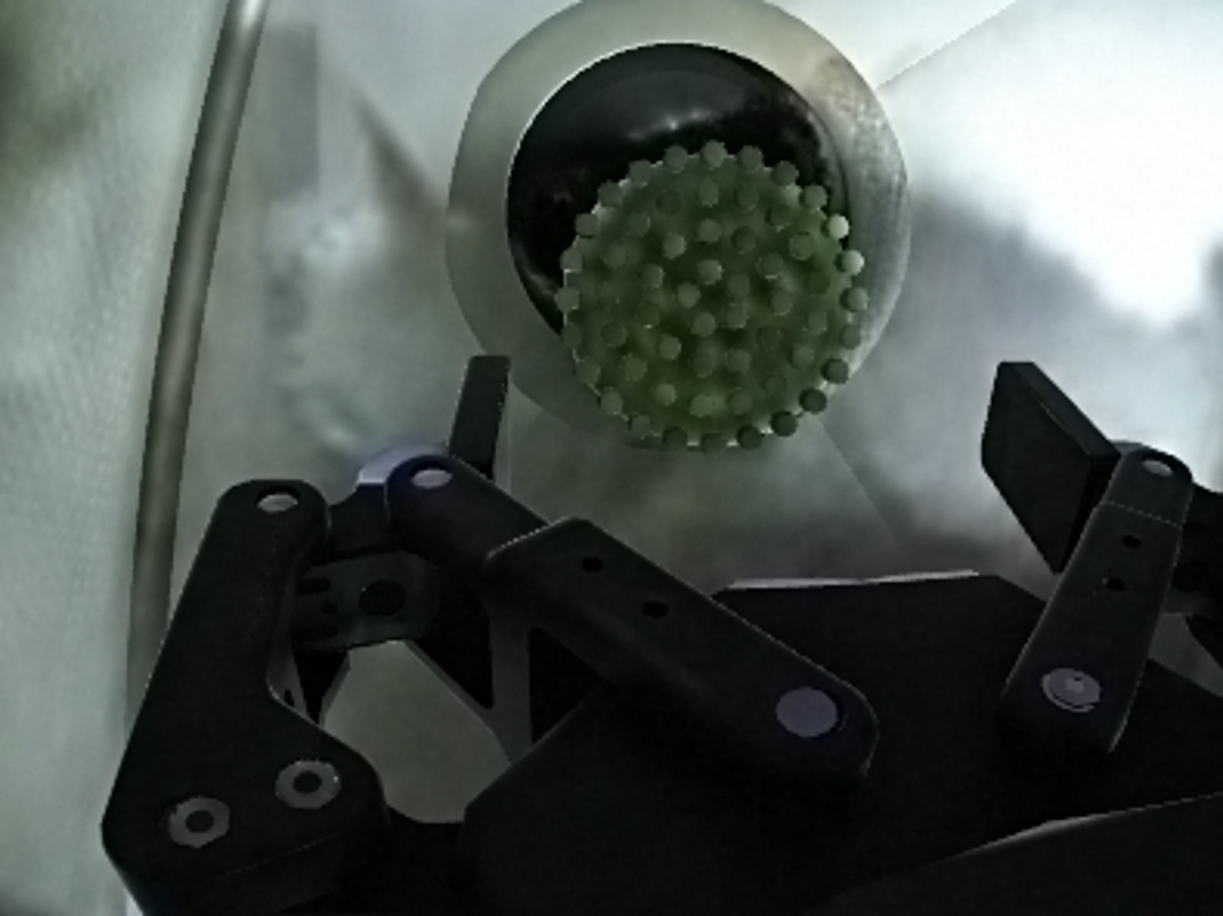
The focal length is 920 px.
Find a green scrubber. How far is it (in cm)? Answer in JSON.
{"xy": [661, 326], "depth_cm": 18.8}
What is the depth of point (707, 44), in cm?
21.6
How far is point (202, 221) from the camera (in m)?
0.22
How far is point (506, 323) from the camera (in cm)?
21.9
